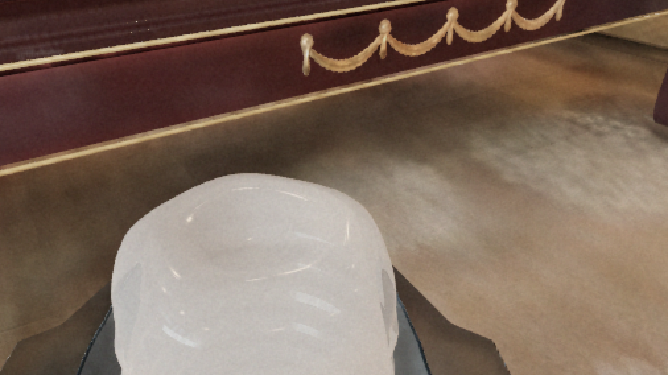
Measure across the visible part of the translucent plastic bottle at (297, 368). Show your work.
Real size ~ 4.9 cm
Edges: (121, 368), (394, 368)
Size in the image = 394 - 121 = 273 px
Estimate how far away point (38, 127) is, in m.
0.502
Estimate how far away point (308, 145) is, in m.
1.227
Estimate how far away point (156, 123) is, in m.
0.559
